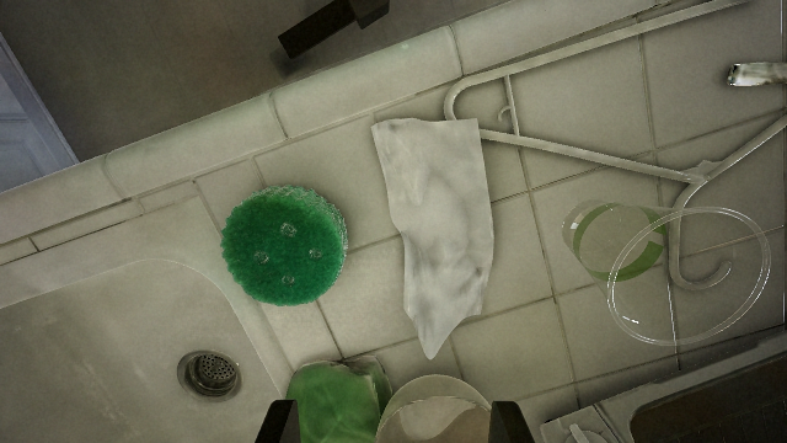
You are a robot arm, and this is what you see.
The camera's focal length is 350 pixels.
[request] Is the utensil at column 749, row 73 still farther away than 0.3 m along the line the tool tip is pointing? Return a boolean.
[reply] False
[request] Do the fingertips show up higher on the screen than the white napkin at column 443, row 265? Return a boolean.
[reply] False.
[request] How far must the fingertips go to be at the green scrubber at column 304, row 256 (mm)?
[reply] That's about 199 mm.
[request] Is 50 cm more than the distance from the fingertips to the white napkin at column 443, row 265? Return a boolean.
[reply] True
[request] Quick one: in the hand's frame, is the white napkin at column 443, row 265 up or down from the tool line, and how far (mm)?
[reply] In the gripper's own frame, the vertical correction needed to align with the white napkin at column 443, row 265 is 43 mm down.
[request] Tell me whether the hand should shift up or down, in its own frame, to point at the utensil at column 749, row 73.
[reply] For pointing at the utensil at column 749, row 73, the required vertical shift in gripper coordinates is up.
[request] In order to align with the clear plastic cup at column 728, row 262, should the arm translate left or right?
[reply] Right, I think.
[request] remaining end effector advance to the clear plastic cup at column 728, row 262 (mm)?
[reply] About 137 mm, forward only.
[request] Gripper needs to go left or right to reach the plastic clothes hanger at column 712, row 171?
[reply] I'd say right.
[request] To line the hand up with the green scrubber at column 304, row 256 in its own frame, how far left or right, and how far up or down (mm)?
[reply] It's 73 mm to the left and 22 mm down in the gripper's frame.
